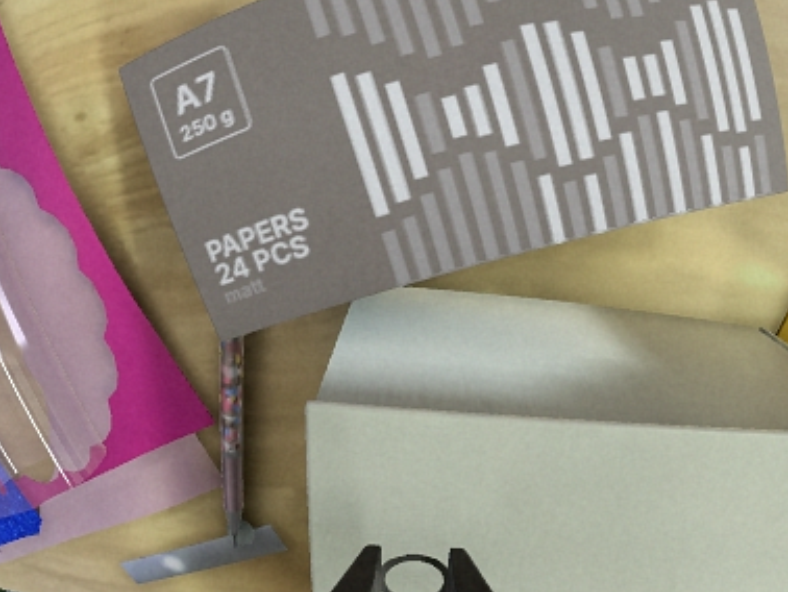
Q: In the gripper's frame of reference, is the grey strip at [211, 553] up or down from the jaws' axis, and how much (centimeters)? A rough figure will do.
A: For the arm to point straight at the grey strip at [211, 553], its up/down shift in the end effector's frame is 12 centimetres down.
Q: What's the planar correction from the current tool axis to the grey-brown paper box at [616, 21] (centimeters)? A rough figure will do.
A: Shift 5 centimetres to the right and 12 centimetres up.
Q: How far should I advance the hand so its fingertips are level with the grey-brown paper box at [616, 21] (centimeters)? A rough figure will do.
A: The grey-brown paper box at [616, 21]: 7 centimetres.
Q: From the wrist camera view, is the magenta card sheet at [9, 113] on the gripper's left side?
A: yes
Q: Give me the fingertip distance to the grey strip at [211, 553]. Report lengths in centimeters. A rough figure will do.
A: Looks like 21 centimetres.
